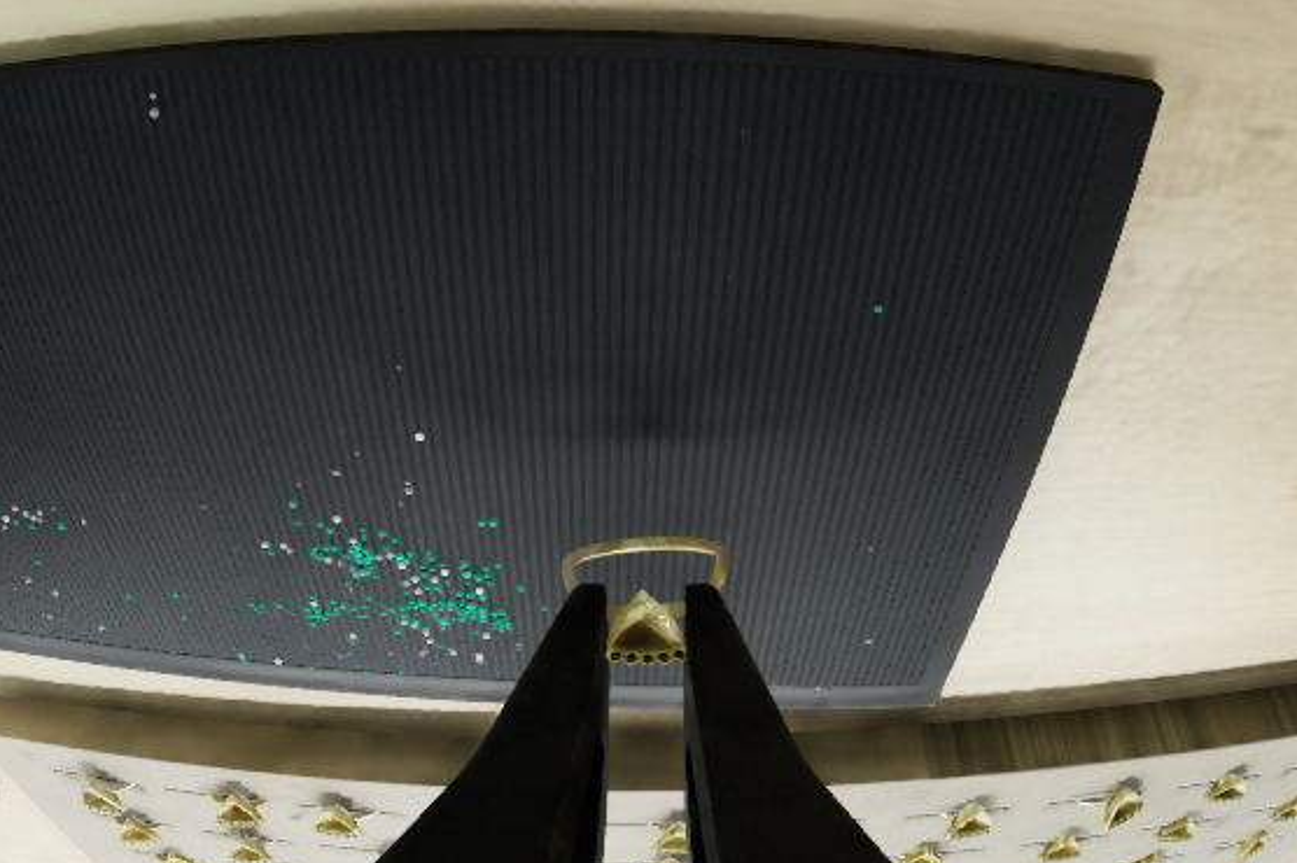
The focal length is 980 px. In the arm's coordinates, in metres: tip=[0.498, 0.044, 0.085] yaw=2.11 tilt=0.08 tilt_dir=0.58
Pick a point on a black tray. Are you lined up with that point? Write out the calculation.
Black tray: at (749, 376)
Where the gripper would land: (647, 494)
Offset right in the image ~ 0.012 m
Offset up in the image ~ 0.018 m
Image right, in the arm's axes = (cos(yaw), sin(yaw)) = (cos(2.11), sin(2.11)) = (-0.513, 0.858)
Image up, in the arm's axes = (-sin(yaw), cos(yaw)) = (-0.858, -0.513)
Move = offset right * image right + offset up * image up = 0.012 * (-0.513, 0.858) + 0.018 * (-0.858, -0.513) = (-0.022, 0.001) m
Goal = tip + move = (0.498, 0.044) + (-0.022, 0.001) = (0.476, 0.045) m
Distance to move = sqrt((-0.022)**2 + 0.001**2) = 0.022 m
Lined up (within 0.02 m)? 0.022 >= 0.02, so no
